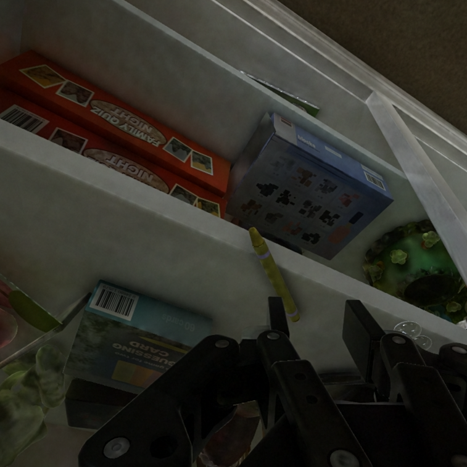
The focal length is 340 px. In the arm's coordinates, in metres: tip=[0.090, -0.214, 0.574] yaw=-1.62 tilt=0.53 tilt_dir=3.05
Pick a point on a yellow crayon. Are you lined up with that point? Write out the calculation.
Yellow crayon: pixel (264, 257)
Spot straight below the gripper: (282, 31)
Gap right in the image: about -0.025 m
Gap up in the image: about -0.001 m
Image right, in the arm's axes = (cos(yaw), sin(yaw)) = (cos(-1.62), sin(-1.62)) = (-0.049, -0.999)
Image up, in the arm's axes = (-sin(yaw), cos(yaw)) = (0.999, -0.049)
Move = gap right * image right + gap up * image up = -0.025 * (-0.049, -0.999) + (-0.001) * (0.999, -0.049) = (0.000, 0.025) m
Target = tip + move = (0.090, -0.214) + (0.000, 0.025) = (0.090, -0.189) m
Length of the move = sqrt(0.000^2 + 0.025^2) = 0.025 m
Lined up (within 0.02 m)? 0.025 >= 0.02, so no
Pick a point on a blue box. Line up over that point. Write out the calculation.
Blue box: pixel (282, 197)
Spot straight below the gripper: (282, 31)
Gap right in the image: about 0.001 m
Gap up in the image: about -0.123 m
Image right, in the arm's axes = (cos(yaw), sin(yaw)) = (cos(-1.62), sin(-1.62)) = (-0.049, -0.999)
Image up, in the arm's axes = (-sin(yaw), cos(yaw)) = (0.999, -0.049)
Move = gap right * image right + gap up * image up = 0.001 * (-0.049, -0.999) + (-0.123) * (0.999, -0.049) = (-0.123, 0.005) m
Target = tip + move = (0.090, -0.214) + (-0.123, 0.005) = (-0.033, -0.209) m
Length of the move = sqrt((-0.123)^2 + 0.005^2) = 0.123 m
Lined up before the move (within 0.02 m)? 0.123 >= 0.02, so no
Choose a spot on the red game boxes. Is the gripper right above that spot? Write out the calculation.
Red game boxes: pixel (126, 133)
Spot straight below the gripper: (282, 31)
Gap right in the image: about -0.190 m
Gap up in the image: about -0.041 m
Image right, in the arm's axes = (cos(yaw), sin(yaw)) = (cos(-1.62), sin(-1.62)) = (-0.049, -0.999)
Image up, in the arm's axes = (-sin(yaw), cos(yaw)) = (0.999, -0.049)
Move = gap right * image right + gap up * image up = -0.190 * (-0.049, -0.999) + (-0.041) * (0.999, -0.049) = (-0.032, 0.192) m
Target = tip + move = (0.090, -0.214) + (-0.032, 0.192) = (0.058, -0.022) m
Length of the move = sqrt((-0.032)^2 + 0.192^2) = 0.195 m
Lined up (within 0.02 m)? 0.195 >= 0.02, so no
